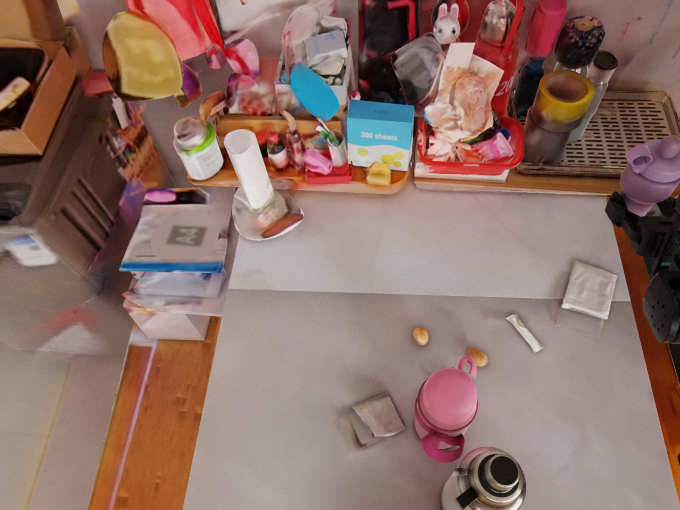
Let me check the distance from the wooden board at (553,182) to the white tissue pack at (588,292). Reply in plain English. Around 27.5 centimetres, point to point.
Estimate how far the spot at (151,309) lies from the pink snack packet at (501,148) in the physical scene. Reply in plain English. Roughly 83.5 centimetres in a straight line.
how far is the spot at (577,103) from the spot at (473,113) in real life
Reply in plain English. Just about 20.9 centimetres.
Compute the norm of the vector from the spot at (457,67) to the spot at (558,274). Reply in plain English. I get 45.4 centimetres.
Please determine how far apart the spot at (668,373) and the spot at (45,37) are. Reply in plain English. I get 166.4 centimetres.
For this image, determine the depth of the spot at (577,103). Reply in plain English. Depth: 100.9 centimetres.
